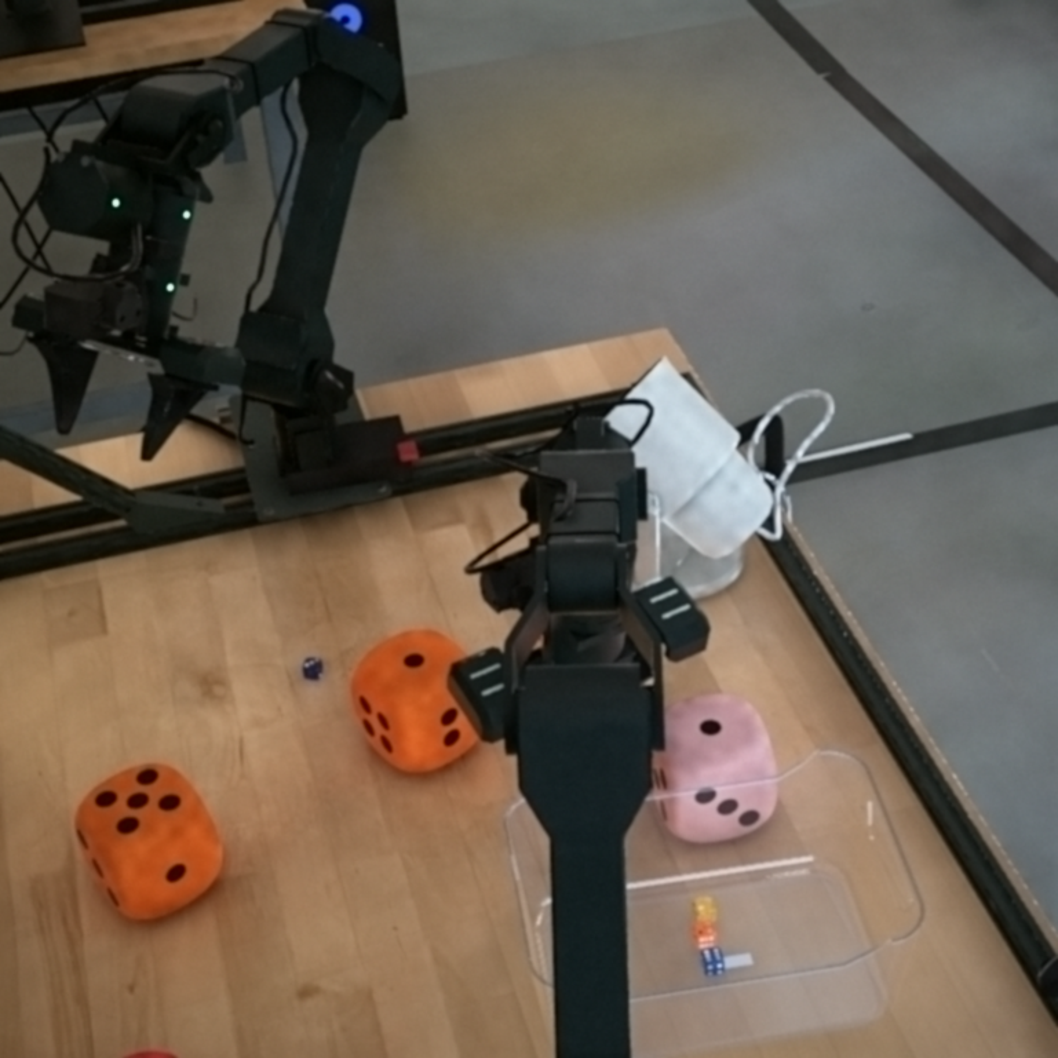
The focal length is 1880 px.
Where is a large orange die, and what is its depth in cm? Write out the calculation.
Pixel: (134, 847)
Opposite edges: (116, 774), (182, 906)
Size in pixels = sqrt((182 - 116)^2 + (906 - 774)^2) = 148 px
True size ≈ 10.6 cm
Distance from the camera = focal length * true size / size in pixels = 1880 * 10.6 / 148 = 134.6 cm
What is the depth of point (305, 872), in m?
1.377
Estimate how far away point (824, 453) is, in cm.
300.3
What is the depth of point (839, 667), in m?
1.509
